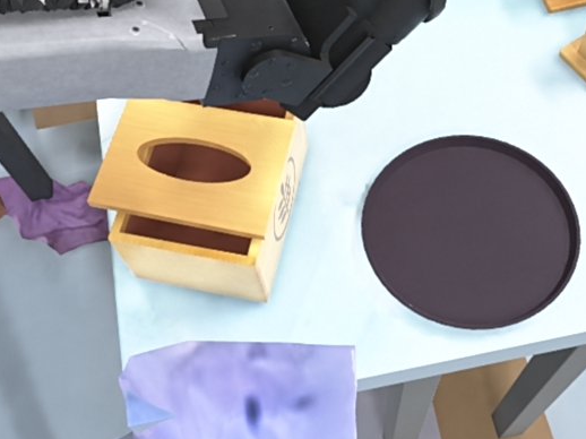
Q: Give me the depth of pixel (404,17). (Unit: mm)
A: around 478 millimetres
Q: what depth is pixel (132,138) at
(Unit: mm)
A: around 630 millimetres
Q: Which object has the greater depth, pixel (123,231) or pixel (206,51)?
A: pixel (123,231)
